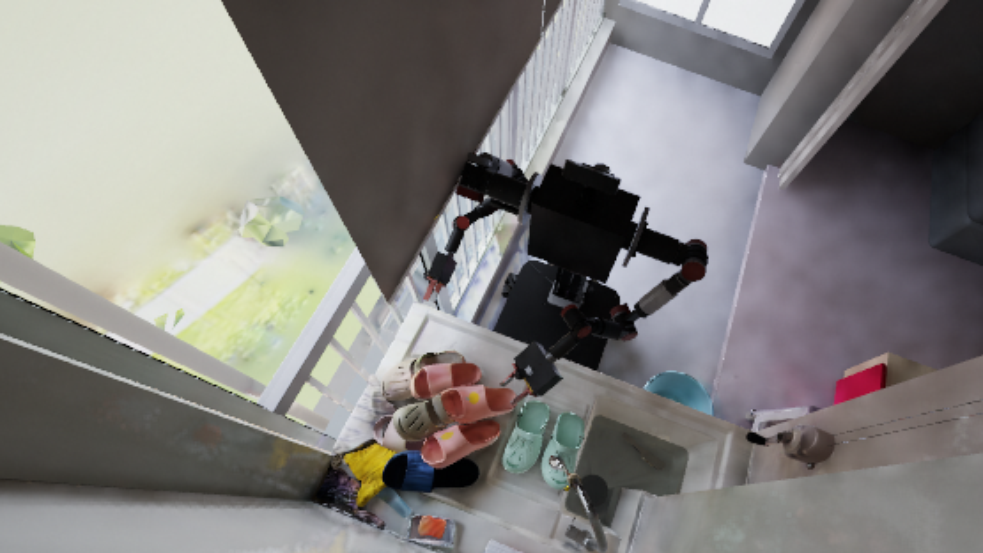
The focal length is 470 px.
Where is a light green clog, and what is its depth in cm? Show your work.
Location: (528, 438)
Endpoints: (514, 473), (540, 402)
Span in pixels = √((540 − 514)² + (473 − 402)²) = 76 px
True span ≈ 23.6 cm
Distance from the camera = focal length × true span / span in pixels = 470 × 23.6 / 76 = 145.9 cm
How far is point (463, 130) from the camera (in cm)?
144.4
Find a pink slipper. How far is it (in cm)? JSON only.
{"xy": [477, 408], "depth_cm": 141.8}
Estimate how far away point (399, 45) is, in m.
0.95
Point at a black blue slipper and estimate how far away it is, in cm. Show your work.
Location: (459, 474)
Endpoints: (383, 471), (479, 471)
Span in pixels = 479 − 383 = 96 px
True span ≈ 27.8 cm
Distance from the camera = focal length × true span / span in pixels = 470 × 27.8 / 96 = 136.1 cm
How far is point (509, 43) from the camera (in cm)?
155.0
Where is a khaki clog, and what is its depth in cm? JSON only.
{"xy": [408, 420], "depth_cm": 134.4}
